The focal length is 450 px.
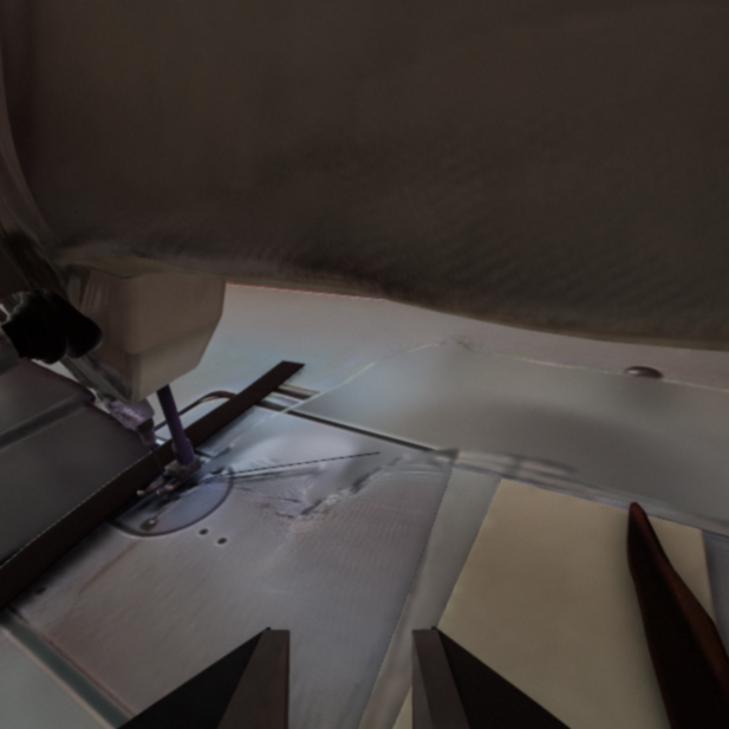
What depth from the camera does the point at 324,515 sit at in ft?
0.761

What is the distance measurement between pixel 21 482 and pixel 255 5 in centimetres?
30.3

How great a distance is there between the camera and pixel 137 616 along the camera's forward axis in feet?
0.623

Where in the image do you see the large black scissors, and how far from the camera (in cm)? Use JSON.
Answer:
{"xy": [713, 715], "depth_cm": 13.0}

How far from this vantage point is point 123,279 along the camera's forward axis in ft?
0.495

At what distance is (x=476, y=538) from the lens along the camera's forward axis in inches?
7.97

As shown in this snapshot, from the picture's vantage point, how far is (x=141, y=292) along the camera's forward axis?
16.1cm

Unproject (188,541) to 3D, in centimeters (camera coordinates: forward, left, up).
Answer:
(22.4, 8.7, -8.8)

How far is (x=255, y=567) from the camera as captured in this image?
0.678ft

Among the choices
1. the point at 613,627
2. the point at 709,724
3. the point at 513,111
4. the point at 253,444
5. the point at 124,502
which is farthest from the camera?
the point at 253,444

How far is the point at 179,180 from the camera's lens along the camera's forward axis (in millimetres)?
103

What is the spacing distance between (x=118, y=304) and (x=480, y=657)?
0.175 meters

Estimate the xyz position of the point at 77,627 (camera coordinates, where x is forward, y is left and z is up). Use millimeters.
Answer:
(187, 119, -109)

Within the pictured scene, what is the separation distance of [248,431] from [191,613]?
5.20 inches

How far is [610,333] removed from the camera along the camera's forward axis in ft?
0.238

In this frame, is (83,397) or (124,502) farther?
(83,397)

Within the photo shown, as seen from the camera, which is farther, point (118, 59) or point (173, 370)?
point (173, 370)

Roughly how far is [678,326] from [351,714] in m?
0.157

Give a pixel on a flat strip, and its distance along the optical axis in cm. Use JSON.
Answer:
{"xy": [84, 514], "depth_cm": 23.8}
